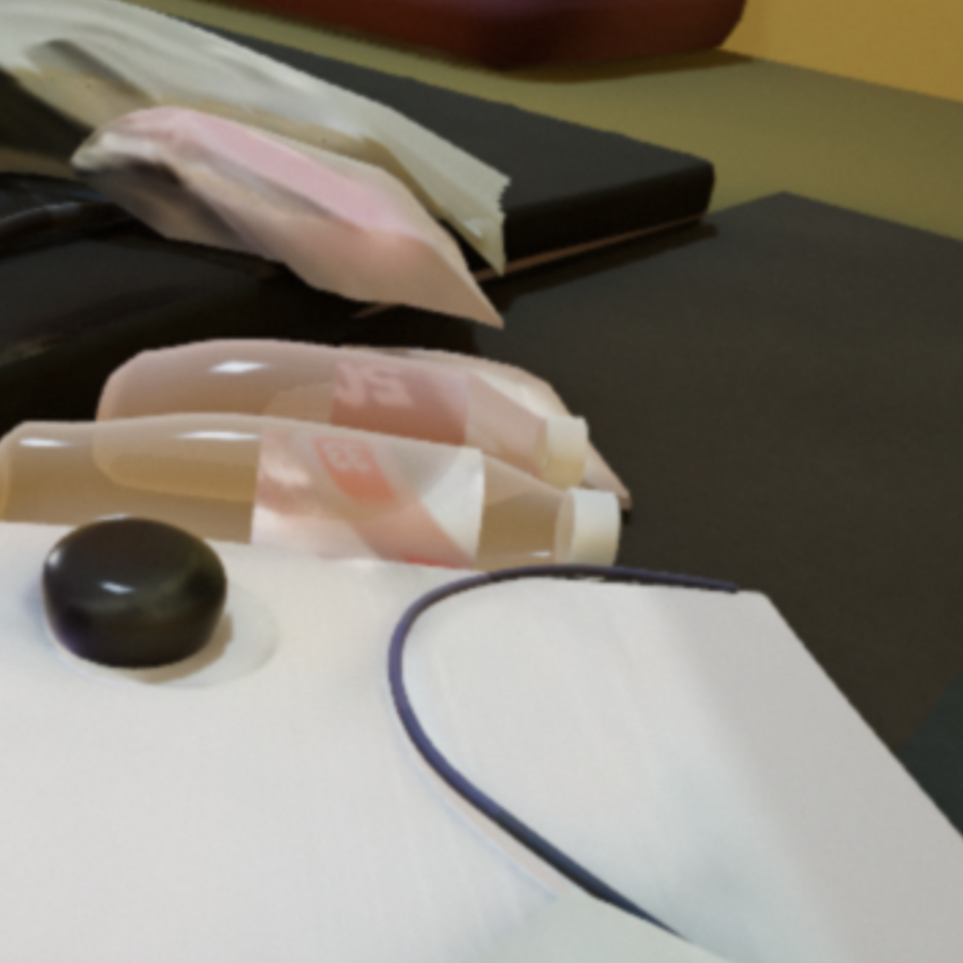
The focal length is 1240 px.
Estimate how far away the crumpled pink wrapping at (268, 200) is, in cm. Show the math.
Real size ~ 18.6 cm
Edges: (82, 139), (467, 267)
Size in the image = sqrt((467 - 82)**2 + (267 - 139)**2) = 406 px
Depth = focal length * real size / size in the image = 1240 * 18.6 / 406 = 56.8 cm
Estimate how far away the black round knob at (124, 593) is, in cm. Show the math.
Real size ~ 5.0 cm
Edges: (41, 593), (227, 593)
Size in the image = 227 - 41 = 186 px
Depth = focal length * real size / size in the image = 1240 * 5.0 / 186 = 33.3 cm
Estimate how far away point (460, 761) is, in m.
0.312
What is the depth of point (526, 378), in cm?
55.2
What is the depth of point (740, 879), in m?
0.287
